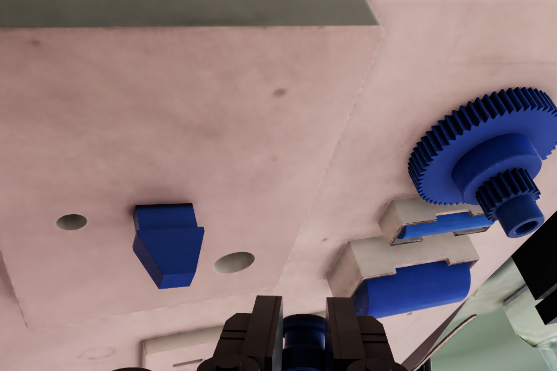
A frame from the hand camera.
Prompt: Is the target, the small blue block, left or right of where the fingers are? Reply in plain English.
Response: Confirmed: left.

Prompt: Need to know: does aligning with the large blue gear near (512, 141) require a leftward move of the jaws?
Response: no

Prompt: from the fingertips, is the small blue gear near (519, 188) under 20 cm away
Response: yes

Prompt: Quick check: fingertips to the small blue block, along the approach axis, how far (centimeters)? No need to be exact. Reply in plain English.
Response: The small blue block is 3 cm ahead.

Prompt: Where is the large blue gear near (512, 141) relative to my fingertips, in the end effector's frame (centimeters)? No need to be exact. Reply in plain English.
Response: It's 8 cm to the right, 4 cm up and 8 cm forward.

